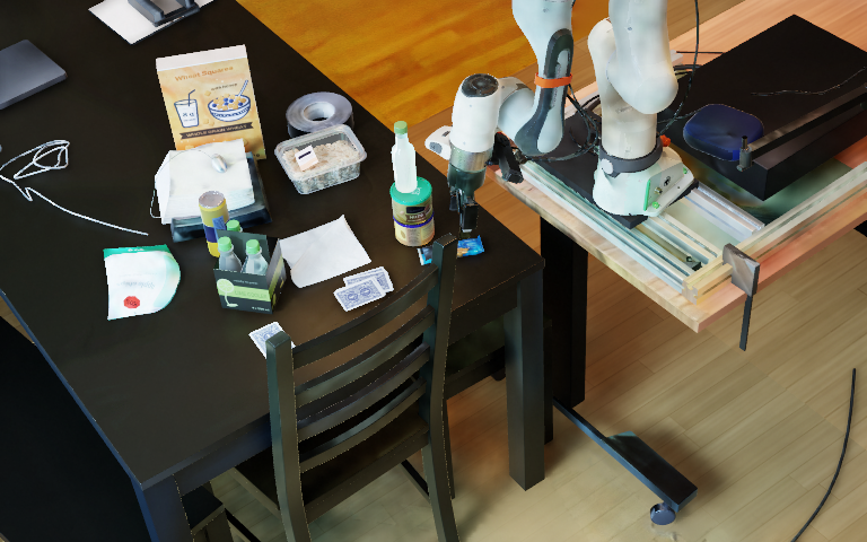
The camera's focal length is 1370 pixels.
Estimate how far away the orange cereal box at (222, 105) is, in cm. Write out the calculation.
True span: about 19.5 cm
Edge pixels: (168, 116), (255, 99)
Apparent span = sqrt((255 - 168)^2 + (116 - 99)^2) = 89 px
Distance from the camera = focal length * true span / apparent span = 1370 * 19.5 / 89 = 300.2 cm
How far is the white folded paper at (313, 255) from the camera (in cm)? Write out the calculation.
True span: about 15.7 cm
Edge pixels: (289, 265), (356, 238)
Apparent span = sqrt((356 - 289)^2 + (265 - 238)^2) = 72 px
Distance from the camera = focal length * true span / apparent span = 1370 * 15.7 / 72 = 298.7 cm
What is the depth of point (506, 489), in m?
3.352
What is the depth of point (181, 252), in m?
2.946
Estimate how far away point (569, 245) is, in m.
3.019
